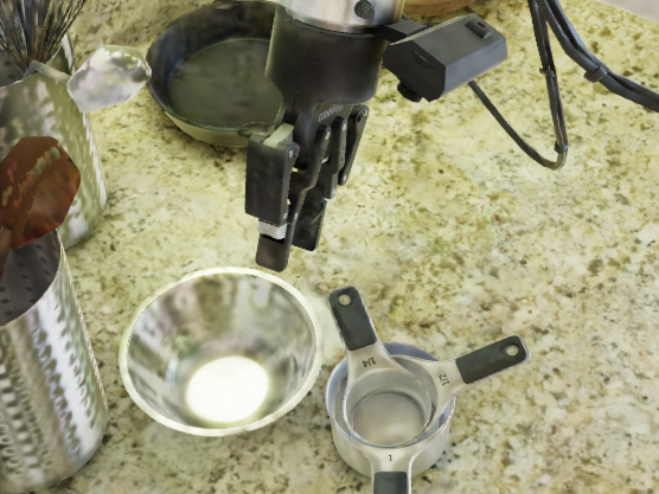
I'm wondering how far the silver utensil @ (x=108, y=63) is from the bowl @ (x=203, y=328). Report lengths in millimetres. ~225 millimeters.
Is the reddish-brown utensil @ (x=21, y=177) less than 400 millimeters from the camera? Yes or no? No.
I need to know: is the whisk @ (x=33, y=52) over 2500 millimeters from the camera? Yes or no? No.
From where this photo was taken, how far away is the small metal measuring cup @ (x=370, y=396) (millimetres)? ~1016 millimeters.
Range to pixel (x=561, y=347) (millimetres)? ~1058 millimeters.
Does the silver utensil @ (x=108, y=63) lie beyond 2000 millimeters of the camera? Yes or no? No.
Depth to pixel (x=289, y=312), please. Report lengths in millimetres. ~1036 millimeters.
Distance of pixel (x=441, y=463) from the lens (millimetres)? ~1001 millimeters.
